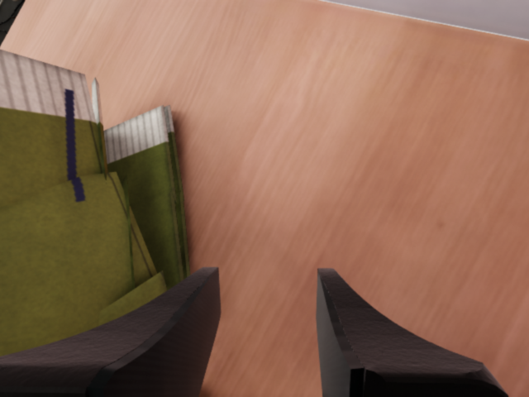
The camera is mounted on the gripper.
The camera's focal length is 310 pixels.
[INFO] gripper tip distance to pixel (498, 283): 123 millimeters
[INFO] pixel (493, 160) lateral displacement from the gripper axis: Right 121 millimeters
[INFO] sideways and up-down gripper shift to pixel (409, 3): Right 85 millimeters, then up 134 millimeters
[INFO] gripper line to pixel (493, 160), vertical (wrist cam): Up 40 millimeters
[INFO] pixel (409, 3) depth along approach from fingertips: 123 millimeters
[INFO] pixel (493, 160) along-axis offset from the fingertips: 67 millimeters
